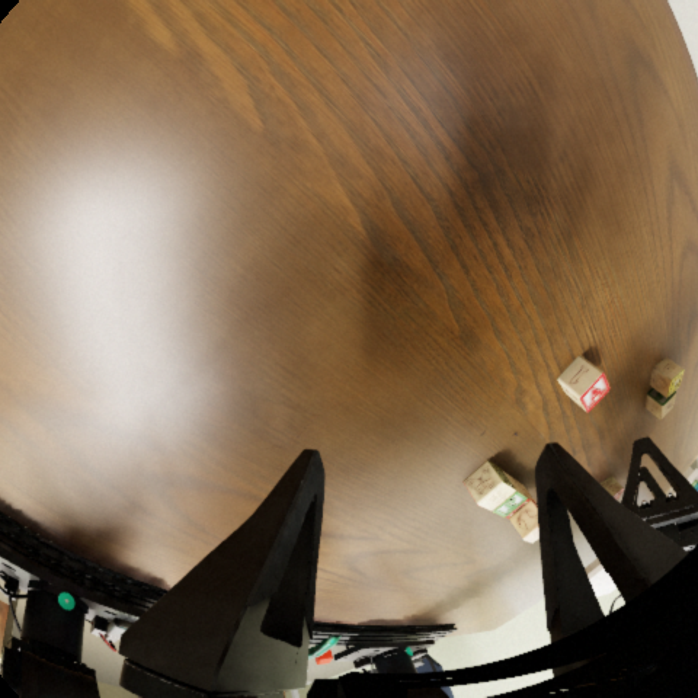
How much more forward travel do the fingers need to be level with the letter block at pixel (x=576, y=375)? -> 5.3 inches
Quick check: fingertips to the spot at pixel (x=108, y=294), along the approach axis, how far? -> 2.3 inches
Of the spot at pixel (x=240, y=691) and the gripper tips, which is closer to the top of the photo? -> the gripper tips
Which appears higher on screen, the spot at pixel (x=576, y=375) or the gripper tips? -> the spot at pixel (x=576, y=375)
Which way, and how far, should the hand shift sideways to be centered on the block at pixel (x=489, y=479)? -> right: 2.6 inches
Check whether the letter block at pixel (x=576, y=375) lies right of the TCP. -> yes
